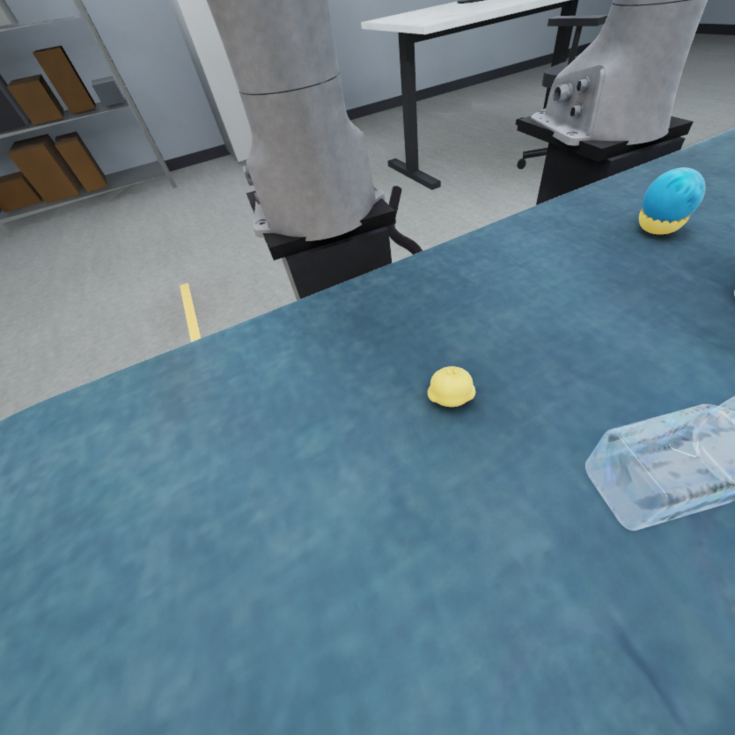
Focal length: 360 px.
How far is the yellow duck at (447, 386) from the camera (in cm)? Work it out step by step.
Physical span ≈ 3.3 cm
Edges: (429, 386), (474, 386)
Apparent span = 474 - 429 = 45 px
Depth = focal length · physical span / apparent span = 360 · 3.3 / 45 = 26.4 cm
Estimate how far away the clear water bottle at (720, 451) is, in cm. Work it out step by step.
Physical span ≈ 5.5 cm
Edges: (708, 404), (734, 500)
Apparent span = √((734 - 708)² + (500 - 404)²) = 99 px
Depth = focal length · physical span / apparent span = 360 · 5.5 / 99 = 20.0 cm
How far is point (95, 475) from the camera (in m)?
0.273
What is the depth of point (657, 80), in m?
0.483
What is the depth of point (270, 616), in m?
0.200
